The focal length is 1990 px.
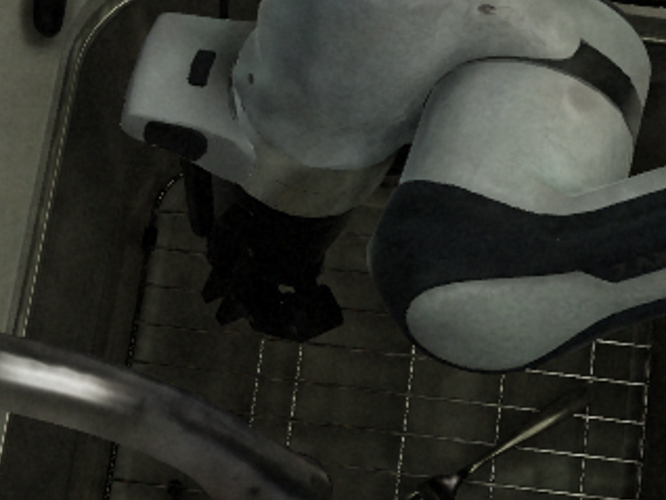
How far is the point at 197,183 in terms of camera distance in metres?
1.07

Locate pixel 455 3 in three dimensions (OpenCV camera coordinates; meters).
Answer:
(0.051, -0.102, 0.818)

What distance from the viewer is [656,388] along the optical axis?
4.379 feet

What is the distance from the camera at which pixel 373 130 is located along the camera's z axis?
2.923 feet

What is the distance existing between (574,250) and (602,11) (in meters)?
0.14

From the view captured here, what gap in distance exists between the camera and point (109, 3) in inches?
47.12

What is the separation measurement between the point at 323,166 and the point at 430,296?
117mm

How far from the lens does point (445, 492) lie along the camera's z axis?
1.29 metres

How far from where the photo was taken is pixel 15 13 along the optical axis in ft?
3.84

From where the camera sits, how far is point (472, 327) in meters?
0.82

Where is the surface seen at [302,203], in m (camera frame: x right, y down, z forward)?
(-0.014, -0.022, 0.939)

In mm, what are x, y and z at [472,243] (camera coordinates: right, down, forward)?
(56, -3, 799)

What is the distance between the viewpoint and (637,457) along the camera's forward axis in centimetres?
131.3

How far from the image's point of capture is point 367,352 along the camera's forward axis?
1334 mm
